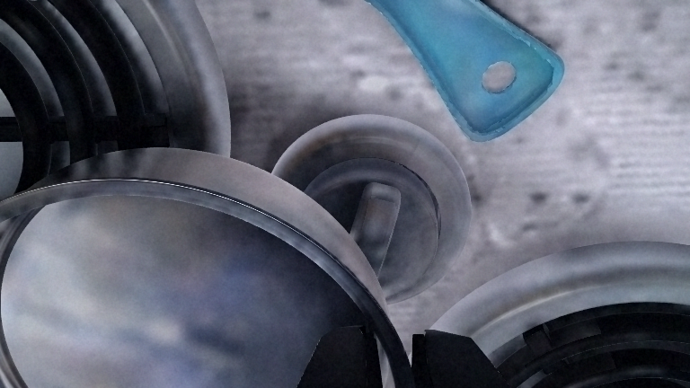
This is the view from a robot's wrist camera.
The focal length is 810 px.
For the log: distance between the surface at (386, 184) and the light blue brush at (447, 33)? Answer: 3.8 cm.
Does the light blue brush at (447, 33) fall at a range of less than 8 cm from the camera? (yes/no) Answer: No.
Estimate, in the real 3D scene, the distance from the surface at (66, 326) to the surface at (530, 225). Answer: 11.7 cm.
